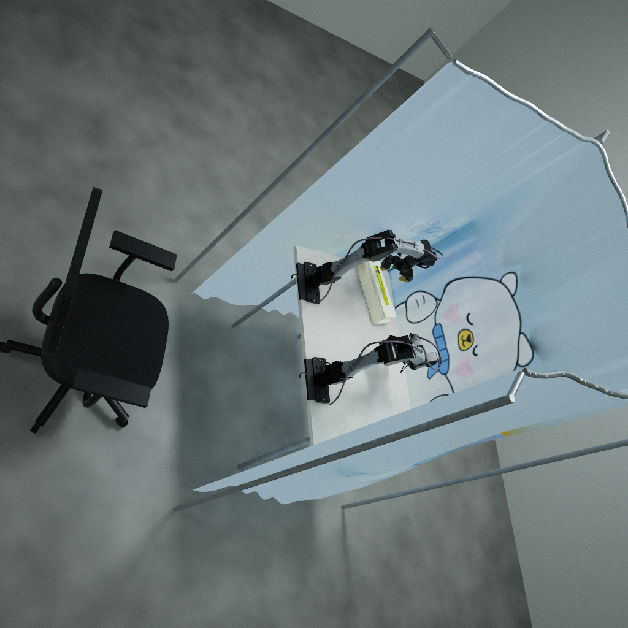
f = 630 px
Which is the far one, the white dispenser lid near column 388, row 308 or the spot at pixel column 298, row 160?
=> the white dispenser lid near column 388, row 308
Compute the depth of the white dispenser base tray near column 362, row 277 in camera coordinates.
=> approx. 3.04 m
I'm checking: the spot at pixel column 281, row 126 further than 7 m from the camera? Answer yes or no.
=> no
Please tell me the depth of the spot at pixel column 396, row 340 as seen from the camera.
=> approx. 2.42 m
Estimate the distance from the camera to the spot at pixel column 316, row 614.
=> approx. 3.08 m
